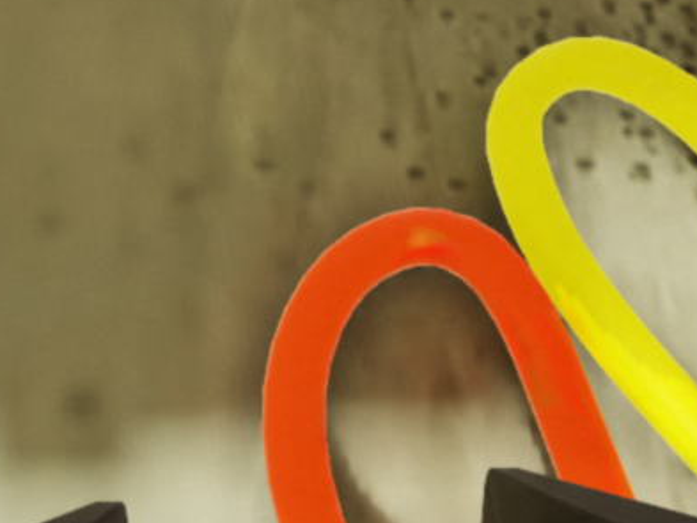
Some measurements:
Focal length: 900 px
In terms of depth, which comes first from the camera: the surface at [547, 98] or the surface at [554, 367]? That's the surface at [554, 367].
What is the distance between the camera and the scissors at pixel [568, 398]? 5.0 in or so.
Not the pixel distance, the real one: how far is the scissors at pixel [568, 398] from the surface at [559, 226]? Best guess: 1.1 in.
The surface at [554, 367] to the surface at [343, 295], how far? roughly 1.3 in
dist the surface at [532, 357] to the surface at [438, 247]? It comes to 0.8 in.
Taking depth into account, what's the distance between the surface at [547, 426] and the surface at [547, 98]? ~2.2 in
